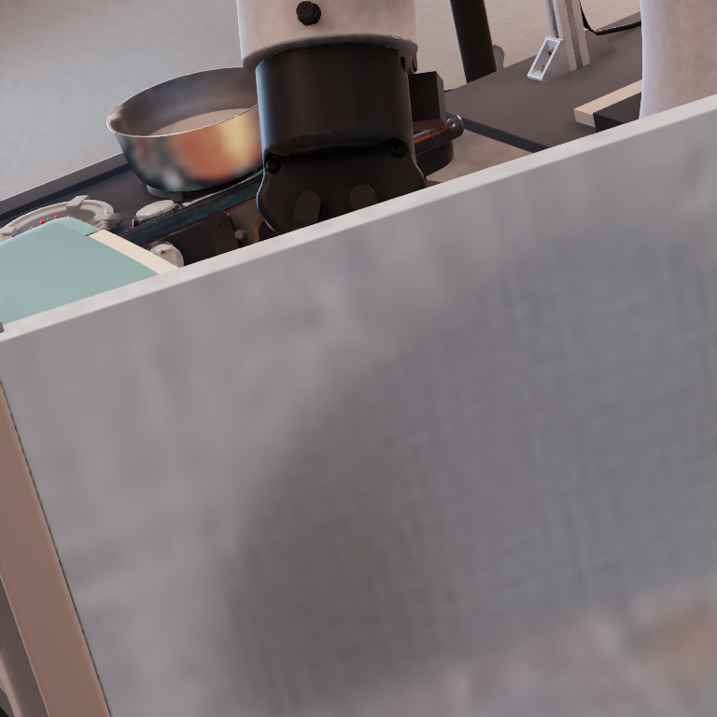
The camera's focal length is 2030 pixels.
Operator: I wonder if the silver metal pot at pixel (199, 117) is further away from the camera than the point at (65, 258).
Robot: yes
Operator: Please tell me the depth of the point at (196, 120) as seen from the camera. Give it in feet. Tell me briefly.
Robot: 5 feet or so.
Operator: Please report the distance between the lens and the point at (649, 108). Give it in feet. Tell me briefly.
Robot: Estimated at 4 feet.
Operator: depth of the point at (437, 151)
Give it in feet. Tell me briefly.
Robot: It's about 5 feet away.
